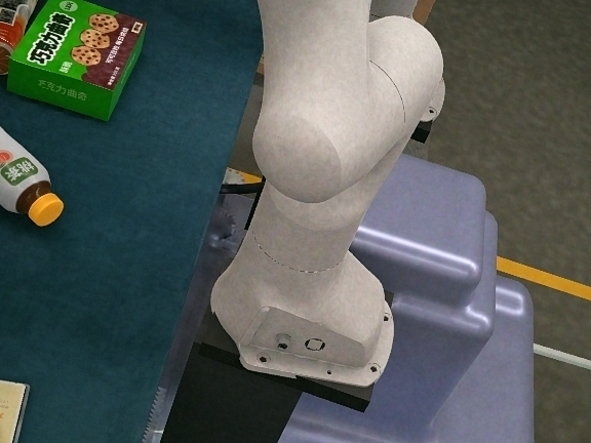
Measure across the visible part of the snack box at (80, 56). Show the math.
True size ≈ 14.7 cm
Opposite edges: (22, 38), (130, 73)
Size in the image = √((130 − 22)² + (73 − 38)²) = 114 px
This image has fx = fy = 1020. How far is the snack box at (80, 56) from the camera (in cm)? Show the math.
Depth = focal length × true size ÷ size in the image = 1020 × 14.7 ÷ 114 = 131.5 cm
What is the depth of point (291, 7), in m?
0.89
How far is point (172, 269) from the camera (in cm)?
123.5
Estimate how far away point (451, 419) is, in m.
1.66
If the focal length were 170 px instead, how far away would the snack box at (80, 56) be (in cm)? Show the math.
Depth = focal length × true size ÷ size in the image = 170 × 14.7 ÷ 114 = 21.9 cm
